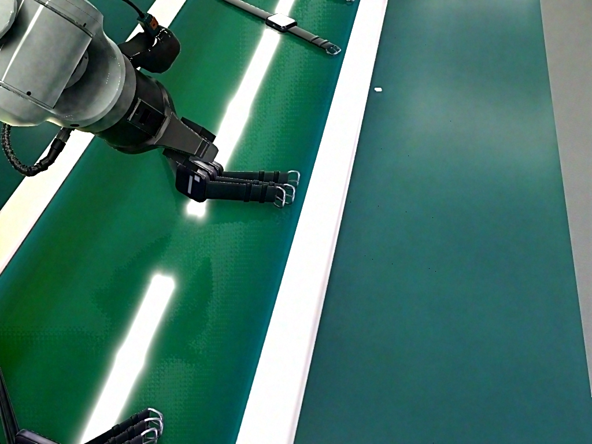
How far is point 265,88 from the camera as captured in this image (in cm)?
107.5

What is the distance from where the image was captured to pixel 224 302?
0.769 metres

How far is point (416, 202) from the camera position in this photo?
3.004ft

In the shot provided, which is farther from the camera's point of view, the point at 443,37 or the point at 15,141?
the point at 443,37

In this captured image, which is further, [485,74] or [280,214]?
[485,74]

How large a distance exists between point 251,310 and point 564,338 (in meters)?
0.303

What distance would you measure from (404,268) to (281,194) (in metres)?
0.161

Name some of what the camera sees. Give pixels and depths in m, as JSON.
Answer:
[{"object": "black watch", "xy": [196, 191], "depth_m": 0.867}]

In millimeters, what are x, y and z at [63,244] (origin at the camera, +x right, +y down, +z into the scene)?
(-233, 23, 807)

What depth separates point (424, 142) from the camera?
39.83 inches

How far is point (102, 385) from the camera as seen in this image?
68.1 cm

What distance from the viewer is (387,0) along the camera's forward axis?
131.9 cm

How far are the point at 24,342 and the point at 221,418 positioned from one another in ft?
0.623

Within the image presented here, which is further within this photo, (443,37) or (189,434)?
(443,37)

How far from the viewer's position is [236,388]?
693 millimetres

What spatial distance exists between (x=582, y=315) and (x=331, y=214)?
1185mm

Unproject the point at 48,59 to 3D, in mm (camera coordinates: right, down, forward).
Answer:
(-174, -114, 566)

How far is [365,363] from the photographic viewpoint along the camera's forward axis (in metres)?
0.726
